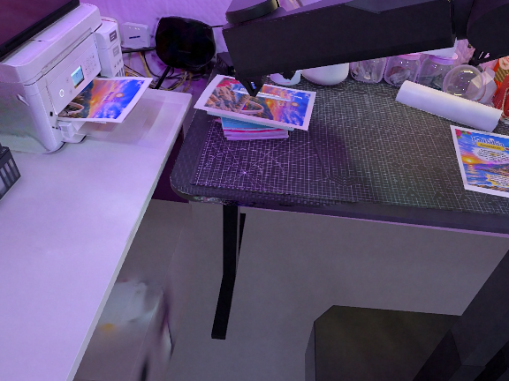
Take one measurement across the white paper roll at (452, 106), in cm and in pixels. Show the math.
Physical size ≈ 29.7 cm
Edge pixels: (399, 89), (497, 121)
Size in the image = √((497 − 399)² + (121 − 89)²) = 103 px
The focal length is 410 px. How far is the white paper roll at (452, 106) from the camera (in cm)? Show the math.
Depth = focal length × physical size ÷ size in the image = 410 × 29.7 ÷ 103 = 118.2 cm
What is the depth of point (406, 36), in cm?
51.9
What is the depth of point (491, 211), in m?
0.93
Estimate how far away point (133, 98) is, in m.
1.03
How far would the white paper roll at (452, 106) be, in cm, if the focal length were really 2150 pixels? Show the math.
Depth = focal length × physical size ÷ size in the image = 2150 × 29.7 ÷ 103 = 620.0 cm
